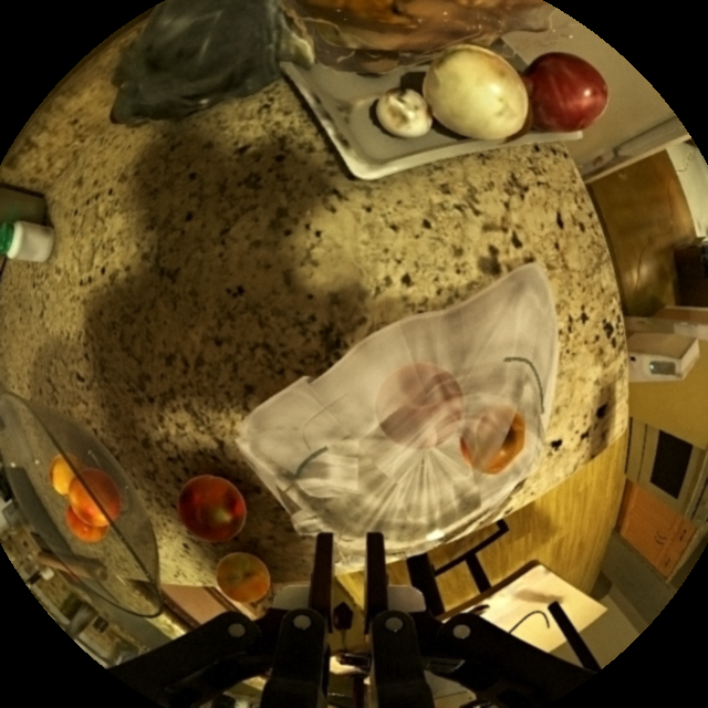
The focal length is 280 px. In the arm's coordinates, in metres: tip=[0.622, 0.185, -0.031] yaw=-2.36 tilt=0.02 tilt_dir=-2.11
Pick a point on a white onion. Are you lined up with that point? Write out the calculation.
White onion: pixel (474, 72)
Spot straight below the gripper: (349, 467)
Gap right in the image ≈ 0.082 m
Gap up in the image ≈ 0.263 m
Image right, in the arm's axes = (cos(yaw), sin(yaw)) = (cos(-2.36), sin(-2.36)) = (-0.710, -0.704)
Image up, in the arm's axes = (-sin(yaw), cos(yaw)) = (0.704, -0.710)
Move = gap right × image right + gap up × image up = 0.082 × (-0.710, -0.704) + 0.263 × (0.704, -0.710) = (0.127, -0.244) m
Target = tip + move = (0.622, 0.185) + (0.127, -0.244) = (0.749, -0.059) m
Distance to move = √(0.127² + (-0.244)²) = 0.275 m
Lined up (within 0.02 m)? 0.275 ≥ 0.02, so no
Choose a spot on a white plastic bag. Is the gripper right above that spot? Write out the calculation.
White plastic bag: pixel (377, 436)
Spot straight below the gripper: (349, 467)
Gap right in the image ≈ 0.016 m
Gap up in the image ≈ 0.022 m
Image right, in the arm's axes = (cos(yaw), sin(yaw)) = (cos(-2.36), sin(-2.36)) = (-0.710, -0.704)
Image up, in the arm's axes = (-sin(yaw), cos(yaw)) = (0.704, -0.710)
Move = gap right × image right + gap up × image up = 0.016 × (-0.710, -0.704) + 0.022 × (0.704, -0.710) = (0.004, -0.027) m
Target = tip + move = (0.622, 0.185) + (0.004, -0.027) = (0.626, 0.158) m
Distance to move = √(0.004² + (-0.027)²) = 0.027 m
Lined up (within 0.02 m)? 0.027 ≥ 0.02, so no
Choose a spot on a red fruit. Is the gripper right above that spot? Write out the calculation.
Red fruit: pixel (211, 500)
Spot straight below the gripper: (349, 467)
Gap right in the image ≈ -0.112 m
Gap up in the image ≈ -0.051 m
Image right, in the arm's axes = (cos(yaw), sin(yaw)) = (cos(-2.36), sin(-2.36)) = (-0.710, -0.704)
Image up, in the arm's axes = (-sin(yaw), cos(yaw)) = (0.704, -0.710)
Move = gap right × image right + gap up × image up = -0.112 × (-0.710, -0.704) + (-0.051) × (0.704, -0.710) = (0.044, 0.115) m
Target = tip + move = (0.622, 0.185) + (0.044, 0.115) = (0.666, 0.300) m
Distance to move = √(0.044² + 0.115²) = 0.123 m
Lined up (within 0.02 m)? 0.123 ≥ 0.02, so no
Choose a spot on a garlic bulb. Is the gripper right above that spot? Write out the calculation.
Garlic bulb: pixel (417, 116)
Spot straight below the gripper: (349, 467)
Gap right in the image ≈ 0.051 m
Gap up in the image ≈ 0.248 m
Image right, in the arm's axes = (cos(yaw), sin(yaw)) = (cos(-2.36), sin(-2.36)) = (-0.710, -0.704)
Image up, in the arm's axes = (-sin(yaw), cos(yaw)) = (0.704, -0.710)
Move = gap right × image right + gap up × image up = 0.051 × (-0.710, -0.704) + 0.248 × (0.704, -0.710) = (0.138, -0.212) m
Target = tip + move = (0.622, 0.185) + (0.138, -0.212) = (0.760, -0.027) m
Distance to move = √(0.138² + (-0.212)²) = 0.253 m
Lined up (within 0.02 m)? 0.253 ≥ 0.02, so no
